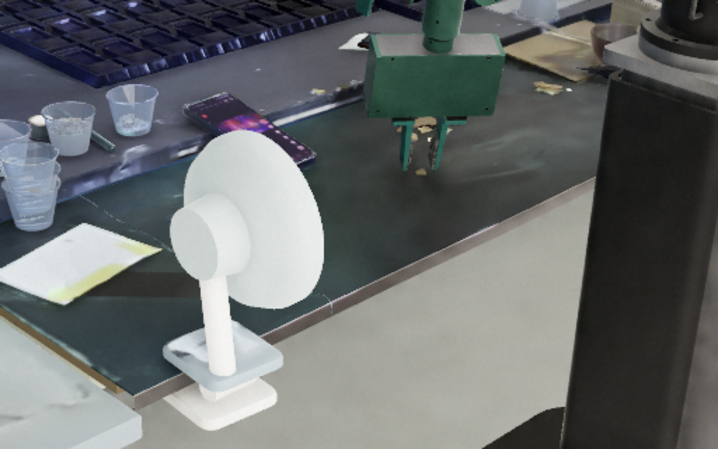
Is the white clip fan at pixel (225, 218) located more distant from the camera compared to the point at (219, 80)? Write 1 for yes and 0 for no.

0

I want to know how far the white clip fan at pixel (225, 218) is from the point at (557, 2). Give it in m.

Just about 1.21 m.

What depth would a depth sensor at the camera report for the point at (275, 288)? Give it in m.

Somewhere near 1.23 m.

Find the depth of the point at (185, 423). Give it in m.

Roughly 2.53 m from the viewpoint.

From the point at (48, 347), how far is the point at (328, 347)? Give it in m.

roughly 1.45 m

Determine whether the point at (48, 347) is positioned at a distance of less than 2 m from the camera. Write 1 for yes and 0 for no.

1

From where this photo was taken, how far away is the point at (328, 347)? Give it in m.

Maybe 2.78 m.

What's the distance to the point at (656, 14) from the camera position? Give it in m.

Roughly 1.39 m.

